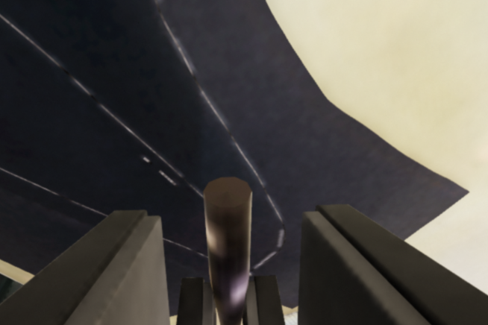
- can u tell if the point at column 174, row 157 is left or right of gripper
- Left.
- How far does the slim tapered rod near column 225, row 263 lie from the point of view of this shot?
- Roughly 7.6 cm.
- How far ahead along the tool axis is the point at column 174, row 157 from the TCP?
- Roughly 13.8 cm.
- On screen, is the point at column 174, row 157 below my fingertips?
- No.
